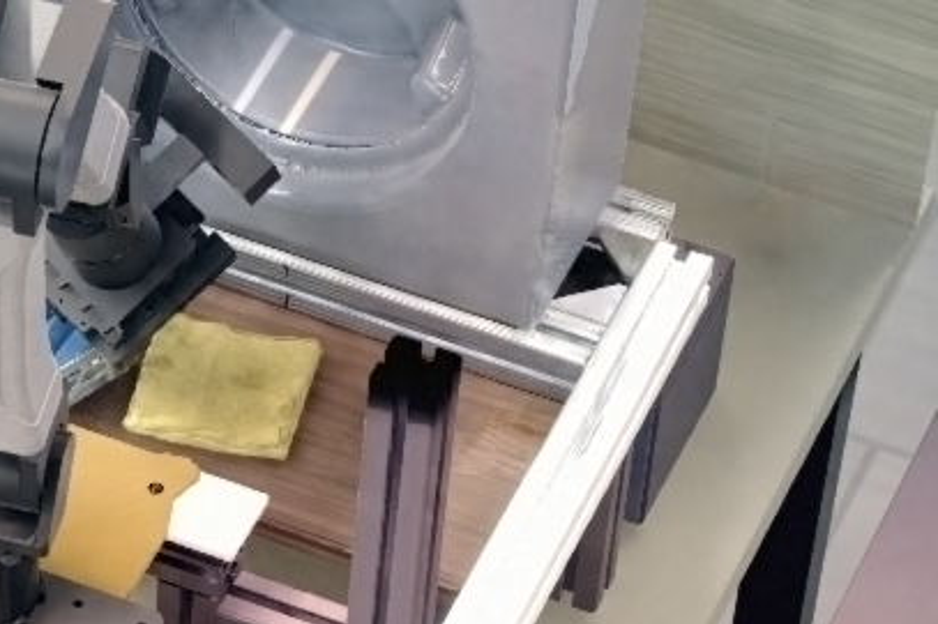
Is the yellow cloth at x=180, y=362 small enough across to fit a 0.52 ft opening? Return JSON. Answer: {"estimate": true}
What depth would a depth sensor at the camera report for the yellow cloth at x=180, y=362? (in feet) Return JSON. Answer: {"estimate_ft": 11.5}
